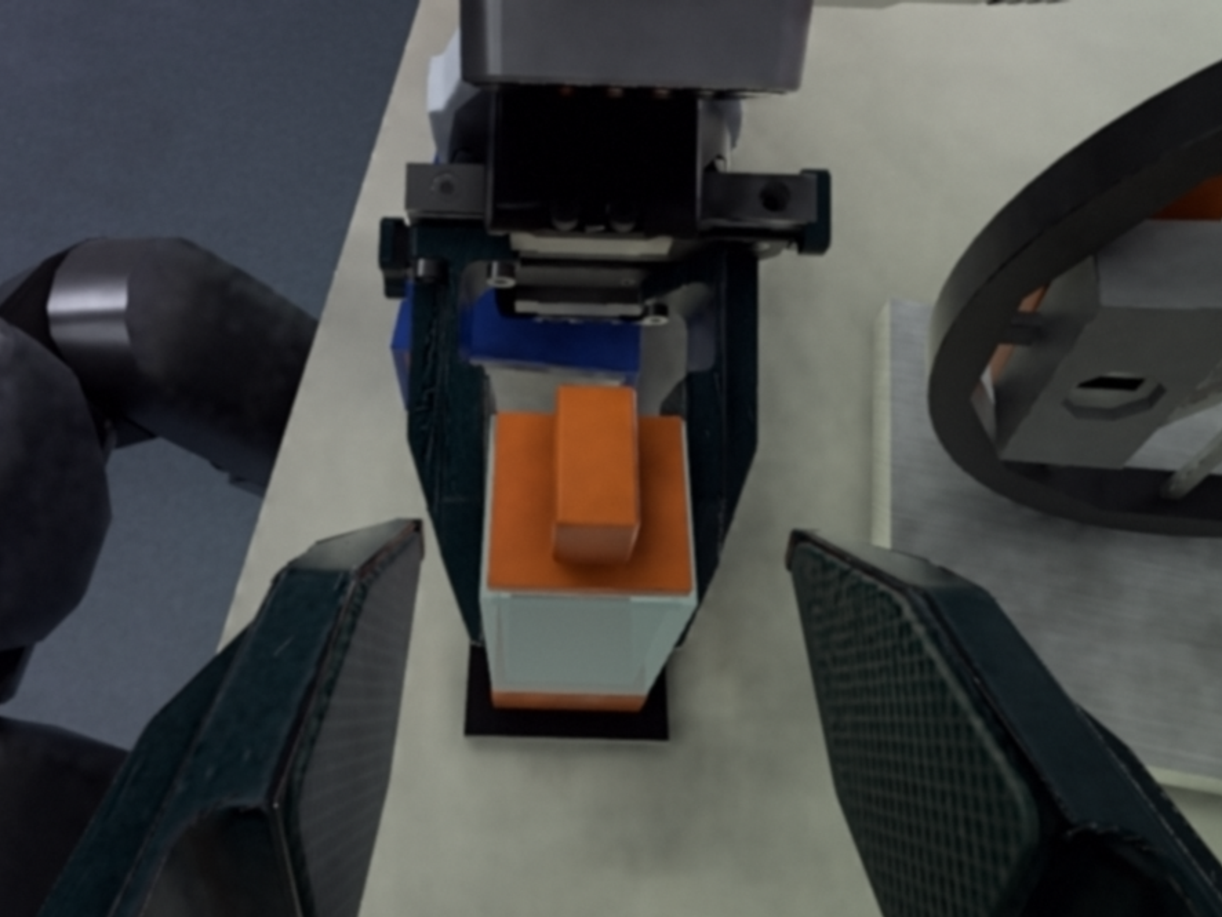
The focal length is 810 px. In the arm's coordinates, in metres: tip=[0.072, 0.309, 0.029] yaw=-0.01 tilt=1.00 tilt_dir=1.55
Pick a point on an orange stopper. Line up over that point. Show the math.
Orange stopper: at (624, 469)
Going straight down, the gripper lands at: (591, 600)
Error right in the image ≈ 0.004 m
Error up in the image ≈ 0.013 m
Image right, in the arm's axes = (cos(yaw), sin(yaw)) = (cos(-0.01), sin(-0.01)) = (1.000, -0.010)
Image up, in the arm's axes = (-sin(yaw), cos(yaw)) = (0.010, 1.000)
Move = error right * image right + error up * image up = 0.004 * (1.000, -0.010) + 0.013 * (0.010, 1.000) = (0.004, 0.013) m
Goal = tip + move = (0.072, 0.309) + (0.004, 0.013) = (0.076, 0.322) m
Distance to move = sqrt(0.004^2 + 0.013^2) = 0.014 m
Lined up before the move (within 0.02 m)? 0.014 < 0.02, so yes
